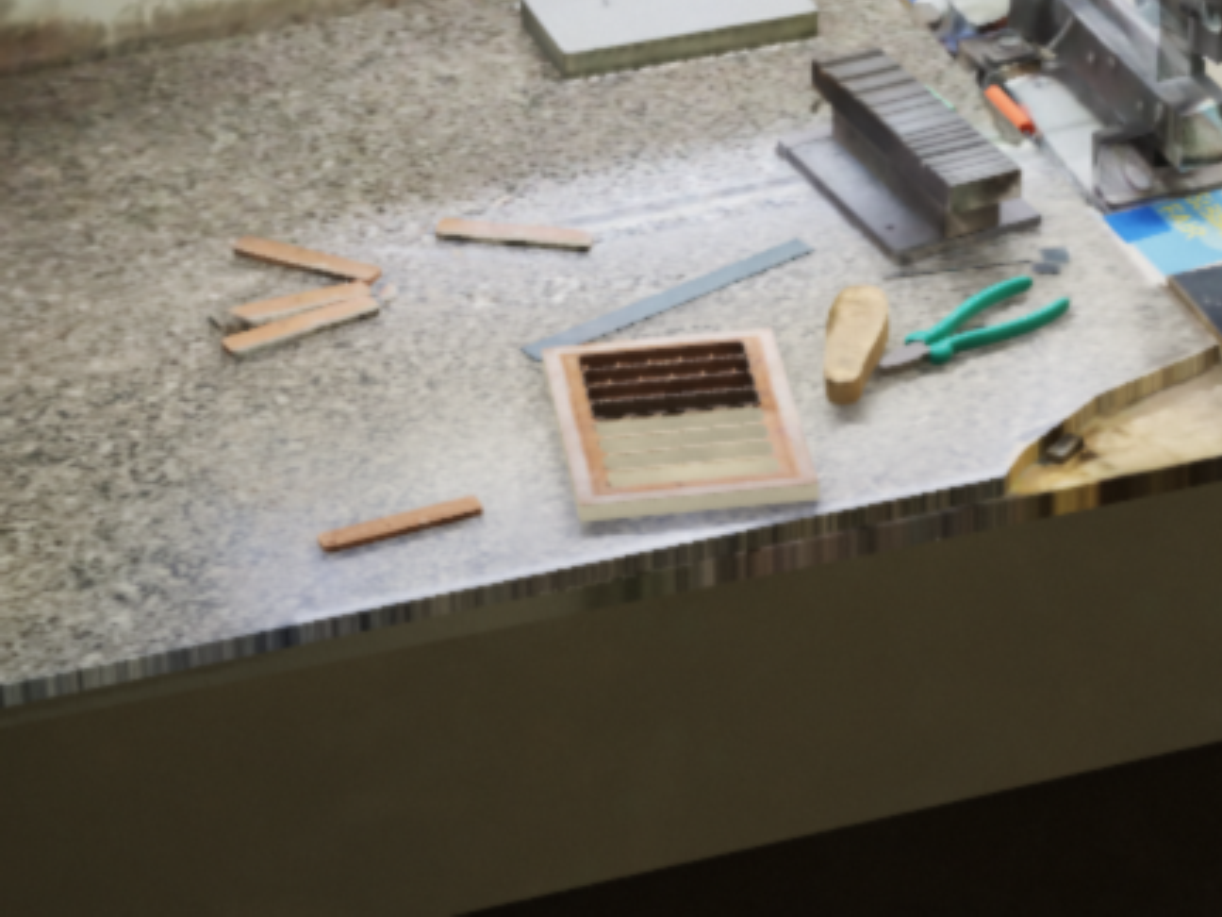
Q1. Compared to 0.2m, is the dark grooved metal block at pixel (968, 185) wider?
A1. Nope.

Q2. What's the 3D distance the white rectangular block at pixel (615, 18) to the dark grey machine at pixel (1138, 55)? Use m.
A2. 0.46m.

